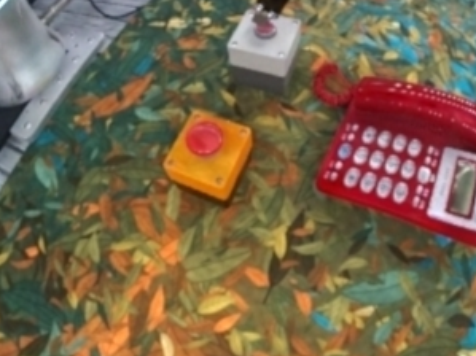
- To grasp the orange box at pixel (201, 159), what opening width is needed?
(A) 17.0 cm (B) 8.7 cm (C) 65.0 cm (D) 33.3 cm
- B
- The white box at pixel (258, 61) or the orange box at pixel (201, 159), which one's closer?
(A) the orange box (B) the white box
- A
